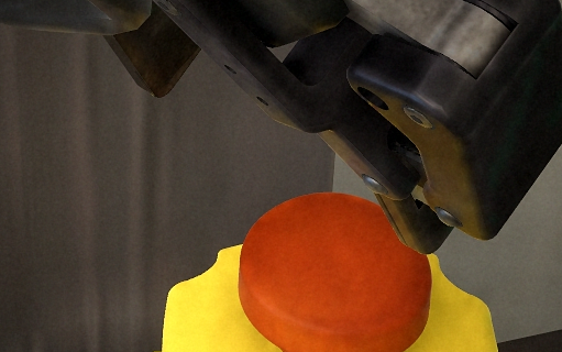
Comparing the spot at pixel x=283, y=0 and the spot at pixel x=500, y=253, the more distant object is the spot at pixel x=500, y=253.
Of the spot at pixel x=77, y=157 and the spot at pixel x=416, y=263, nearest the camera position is the spot at pixel x=416, y=263.
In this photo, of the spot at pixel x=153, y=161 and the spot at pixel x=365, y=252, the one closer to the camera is the spot at pixel x=365, y=252.
